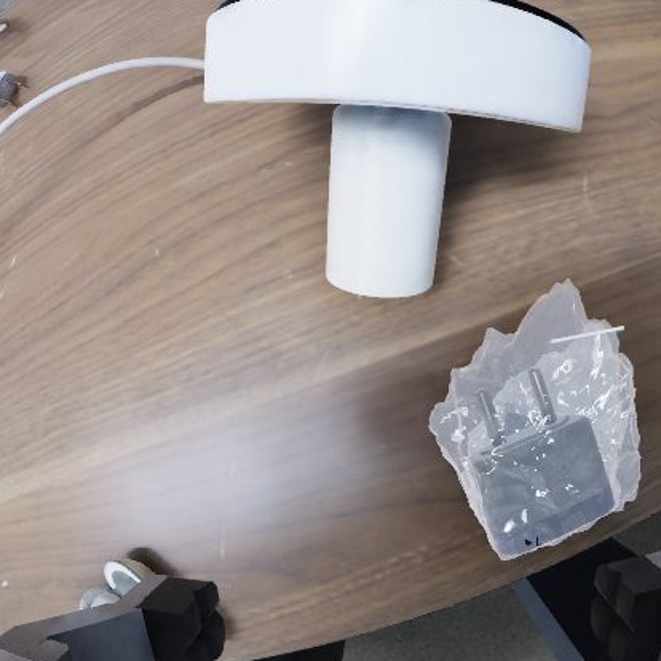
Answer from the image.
Find the distance between the adapter seen at [564, 430] and the spot at [19, 382].
Options: 4.1 inches | 9.6 inches | 6.2 inches
9.6 inches

Find the distance between the spot at [106, 275] and the white round lamp seen at [379, 56].
Options: 6.6 inches | 51.3 inches | 13.0 inches | 25.8 inches
6.6 inches

Find the distance between the spot at [581, 160] and the spot at [344, 139].
Options: 2.7 inches | 4.7 inches
4.7 inches

Find the distance between the spot at [414, 118] and the spot at [251, 13].
Options: 8.1 inches | 15.4 inches | 4.3 inches | 2.2 inches
2.2 inches

Estimate the extra distance from the camera to the spot at [106, 275] compared with the adapter seen at [564, 430].
Options: 3.0 inches | 1.4 inches
3.0 inches

What distance separates the spot at [383, 193] from the camera?
Options: 2.3 inches | 3.5 inches | 5.4 inches | 8.3 inches
5.4 inches

